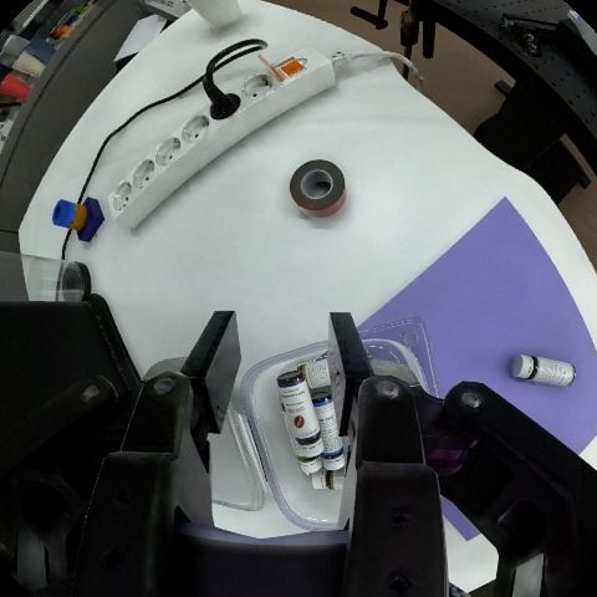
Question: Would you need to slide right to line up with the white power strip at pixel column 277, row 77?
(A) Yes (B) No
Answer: B

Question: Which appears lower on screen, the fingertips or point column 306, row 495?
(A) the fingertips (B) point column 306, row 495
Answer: B

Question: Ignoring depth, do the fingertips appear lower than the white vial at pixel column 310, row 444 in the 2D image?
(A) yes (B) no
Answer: B

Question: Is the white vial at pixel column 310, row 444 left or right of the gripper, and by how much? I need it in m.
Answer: 0.016 m right

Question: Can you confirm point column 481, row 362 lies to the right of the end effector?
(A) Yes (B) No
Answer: A

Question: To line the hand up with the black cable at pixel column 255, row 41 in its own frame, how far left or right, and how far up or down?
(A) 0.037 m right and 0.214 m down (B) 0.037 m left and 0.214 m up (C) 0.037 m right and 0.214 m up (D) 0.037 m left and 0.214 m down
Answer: B

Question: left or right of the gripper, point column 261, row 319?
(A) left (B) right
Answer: A

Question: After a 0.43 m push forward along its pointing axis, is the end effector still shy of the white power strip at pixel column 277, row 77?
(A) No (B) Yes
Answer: A

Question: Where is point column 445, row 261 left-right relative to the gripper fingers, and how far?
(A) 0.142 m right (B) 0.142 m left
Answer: A

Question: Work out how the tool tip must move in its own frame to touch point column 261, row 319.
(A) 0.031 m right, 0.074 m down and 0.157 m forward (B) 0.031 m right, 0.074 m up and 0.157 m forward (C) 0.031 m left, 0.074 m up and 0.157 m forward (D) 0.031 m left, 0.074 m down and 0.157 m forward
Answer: D

